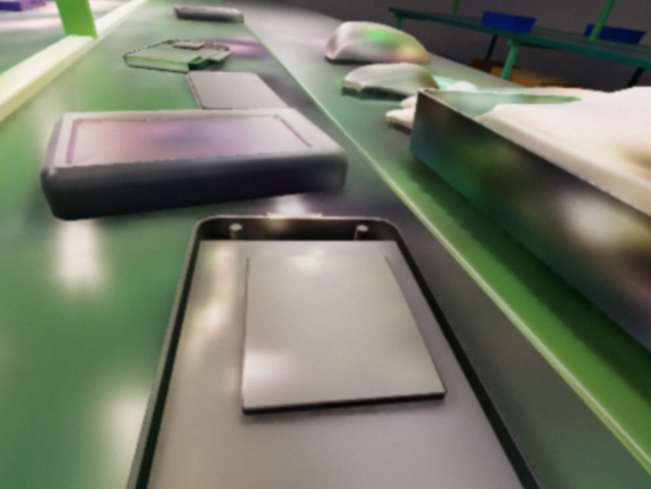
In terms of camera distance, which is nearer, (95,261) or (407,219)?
(95,261)

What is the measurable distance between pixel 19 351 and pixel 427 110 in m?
0.315

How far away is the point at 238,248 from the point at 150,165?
0.289 feet

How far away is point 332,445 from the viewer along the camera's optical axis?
0.105m

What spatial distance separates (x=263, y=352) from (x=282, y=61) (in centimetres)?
71.3

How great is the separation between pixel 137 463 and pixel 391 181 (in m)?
0.266

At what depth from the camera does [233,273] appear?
0.168m

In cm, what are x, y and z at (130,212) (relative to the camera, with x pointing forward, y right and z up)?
(22.5, -12.4, 1.9)

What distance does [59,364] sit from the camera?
0.441 ft

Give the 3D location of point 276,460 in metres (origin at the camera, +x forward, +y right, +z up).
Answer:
(0.099, -0.015, -0.065)

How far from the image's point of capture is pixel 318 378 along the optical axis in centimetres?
11.9

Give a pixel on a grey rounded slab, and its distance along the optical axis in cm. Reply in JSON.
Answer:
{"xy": [78, 175], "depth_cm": 20.5}

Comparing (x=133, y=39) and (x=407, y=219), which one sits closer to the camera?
(x=407, y=219)

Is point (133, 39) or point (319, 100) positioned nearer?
point (319, 100)

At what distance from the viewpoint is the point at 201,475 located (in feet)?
0.309

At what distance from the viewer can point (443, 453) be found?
10.6 cm

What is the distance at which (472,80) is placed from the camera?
769 millimetres

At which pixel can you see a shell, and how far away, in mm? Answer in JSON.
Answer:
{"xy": [371, 421], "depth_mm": 113}

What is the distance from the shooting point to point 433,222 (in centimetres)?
25.4
